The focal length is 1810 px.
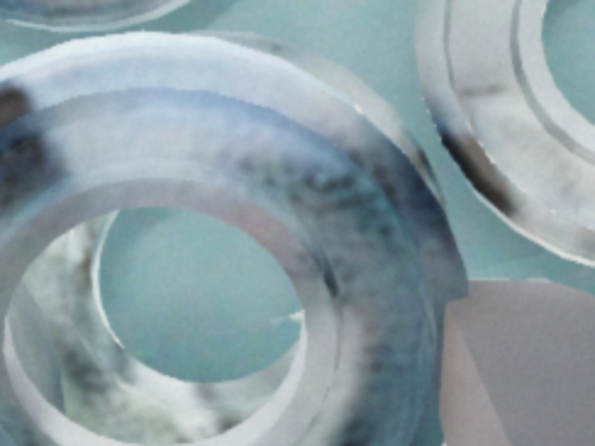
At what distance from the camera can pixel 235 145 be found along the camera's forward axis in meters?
0.13

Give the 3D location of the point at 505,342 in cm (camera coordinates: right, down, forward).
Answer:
(1.4, 0.8, 12.8)

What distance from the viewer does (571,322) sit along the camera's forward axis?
0.13 metres

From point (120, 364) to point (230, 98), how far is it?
0.05 metres

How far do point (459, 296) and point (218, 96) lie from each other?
2.4cm

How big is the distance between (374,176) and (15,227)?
0.03 metres

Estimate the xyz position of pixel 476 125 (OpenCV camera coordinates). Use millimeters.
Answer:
(18, -10, 181)

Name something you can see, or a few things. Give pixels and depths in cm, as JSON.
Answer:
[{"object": "blue-grey ring", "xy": [403, 266], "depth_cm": 13.8}]

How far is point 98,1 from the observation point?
18.6 centimetres

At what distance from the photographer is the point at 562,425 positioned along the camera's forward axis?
0.11 metres

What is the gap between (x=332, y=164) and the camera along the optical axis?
0.13m

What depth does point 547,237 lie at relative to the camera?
176 mm

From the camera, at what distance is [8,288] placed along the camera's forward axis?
13.4 centimetres

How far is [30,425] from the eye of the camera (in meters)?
0.14
